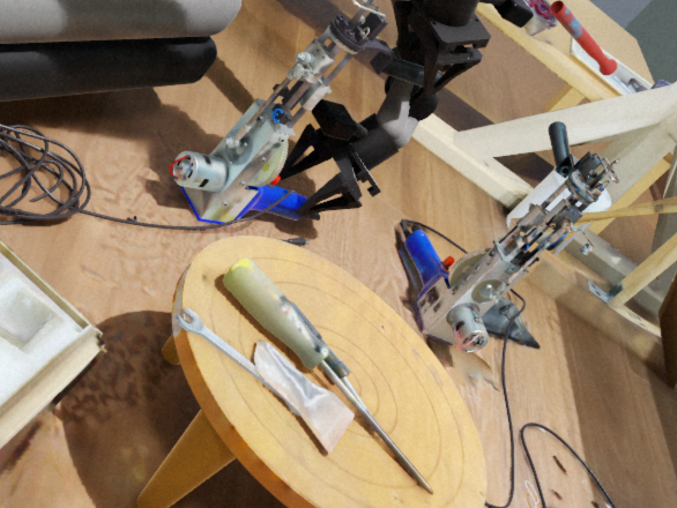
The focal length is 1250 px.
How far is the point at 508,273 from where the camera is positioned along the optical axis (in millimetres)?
1556

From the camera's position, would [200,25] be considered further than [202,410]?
Yes

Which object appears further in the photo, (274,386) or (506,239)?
(506,239)

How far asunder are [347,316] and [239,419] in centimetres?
24.5

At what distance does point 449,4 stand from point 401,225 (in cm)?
47.9

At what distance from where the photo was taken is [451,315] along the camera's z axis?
158.3 cm

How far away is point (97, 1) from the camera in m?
1.221

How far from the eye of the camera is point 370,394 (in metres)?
1.137

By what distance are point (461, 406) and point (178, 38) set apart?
548 millimetres

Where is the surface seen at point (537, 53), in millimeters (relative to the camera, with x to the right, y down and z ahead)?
(328, -329, 2038)

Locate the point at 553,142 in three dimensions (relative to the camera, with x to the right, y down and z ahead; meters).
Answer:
(0.280, -0.145, 1.615)

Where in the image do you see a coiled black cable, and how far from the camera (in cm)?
[9, 210], 119.0 cm

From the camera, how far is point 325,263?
124.8cm

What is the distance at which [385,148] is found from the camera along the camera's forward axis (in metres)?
1.513

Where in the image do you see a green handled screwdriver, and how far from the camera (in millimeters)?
(258, 304), 1081 millimeters

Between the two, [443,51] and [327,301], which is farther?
[443,51]

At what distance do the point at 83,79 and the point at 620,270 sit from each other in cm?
118.1

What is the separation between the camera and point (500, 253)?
1546 millimetres

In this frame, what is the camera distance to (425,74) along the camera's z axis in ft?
4.565
